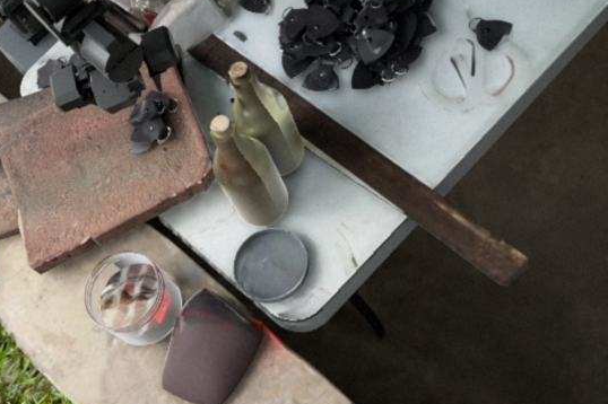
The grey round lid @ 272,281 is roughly 110 mm across.
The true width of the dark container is 118 mm.
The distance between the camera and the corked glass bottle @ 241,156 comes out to 1052 mm.
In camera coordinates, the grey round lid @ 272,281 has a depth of 1145 mm.
